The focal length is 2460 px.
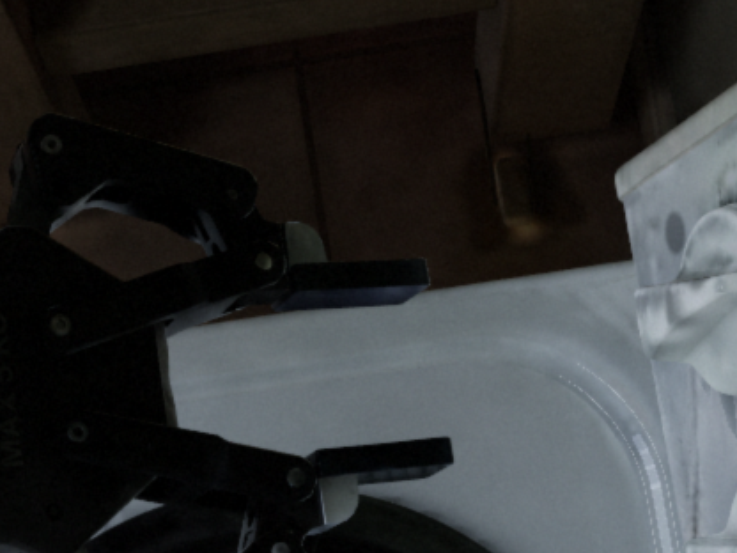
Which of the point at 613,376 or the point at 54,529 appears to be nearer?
the point at 54,529

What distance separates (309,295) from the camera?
631 mm

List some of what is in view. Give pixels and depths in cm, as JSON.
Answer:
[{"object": "stove knob", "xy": [723, 300], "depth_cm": 64.8}]

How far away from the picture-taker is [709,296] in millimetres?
647

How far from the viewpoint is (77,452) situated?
1.930 feet

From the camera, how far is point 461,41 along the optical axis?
5.939ft

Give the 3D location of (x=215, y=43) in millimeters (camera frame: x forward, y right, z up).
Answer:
(1516, -94, 143)

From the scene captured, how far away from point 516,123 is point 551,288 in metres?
0.873

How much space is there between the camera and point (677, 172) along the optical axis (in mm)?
707

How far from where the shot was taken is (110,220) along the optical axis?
1.786 m

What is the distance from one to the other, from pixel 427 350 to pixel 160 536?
0.112 metres

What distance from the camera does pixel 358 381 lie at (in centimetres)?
85.5

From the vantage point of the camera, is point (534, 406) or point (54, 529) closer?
point (54, 529)

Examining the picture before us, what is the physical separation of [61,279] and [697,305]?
16.9 cm

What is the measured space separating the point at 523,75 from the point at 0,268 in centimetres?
104.1

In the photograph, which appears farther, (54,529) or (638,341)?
(638,341)

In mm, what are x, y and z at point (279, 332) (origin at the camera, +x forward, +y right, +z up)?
(854, -31, -19)

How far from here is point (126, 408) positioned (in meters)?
0.602
